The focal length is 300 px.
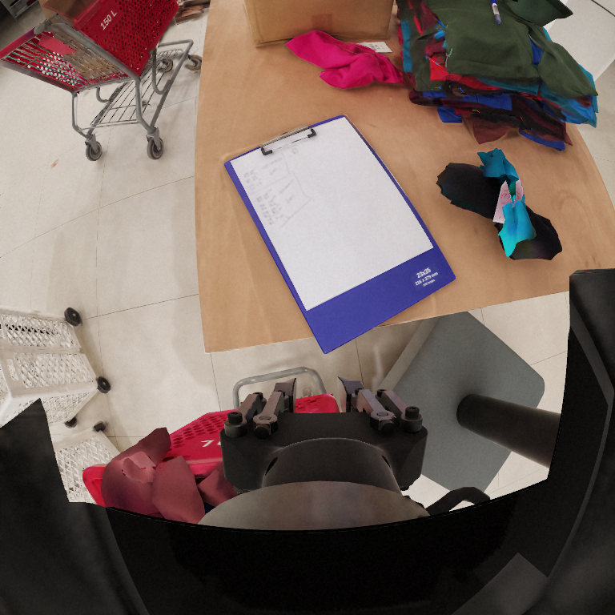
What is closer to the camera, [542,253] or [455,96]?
[542,253]

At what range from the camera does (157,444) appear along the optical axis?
1.271 ft

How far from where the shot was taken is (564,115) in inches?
14.41

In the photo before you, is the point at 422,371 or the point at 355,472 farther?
the point at 422,371

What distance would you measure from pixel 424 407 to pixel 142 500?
868 mm

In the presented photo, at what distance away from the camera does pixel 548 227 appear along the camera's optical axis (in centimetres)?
40.2

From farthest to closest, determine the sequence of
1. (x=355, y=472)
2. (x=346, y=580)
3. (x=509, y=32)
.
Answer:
(x=509, y=32)
(x=355, y=472)
(x=346, y=580)

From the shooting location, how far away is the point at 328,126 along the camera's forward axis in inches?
18.04

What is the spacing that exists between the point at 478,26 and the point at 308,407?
801 millimetres

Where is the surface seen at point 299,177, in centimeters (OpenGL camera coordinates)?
(-1.3, 20.5, -44.4)

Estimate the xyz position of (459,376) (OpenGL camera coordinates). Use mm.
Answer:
(522, -238, -927)

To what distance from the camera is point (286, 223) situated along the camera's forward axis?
433 millimetres

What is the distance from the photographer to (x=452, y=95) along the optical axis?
0.44m

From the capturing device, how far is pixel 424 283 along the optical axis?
0.42 metres

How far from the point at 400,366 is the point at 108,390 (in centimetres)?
127.9

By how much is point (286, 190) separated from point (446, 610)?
477mm

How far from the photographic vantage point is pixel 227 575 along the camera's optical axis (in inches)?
0.54
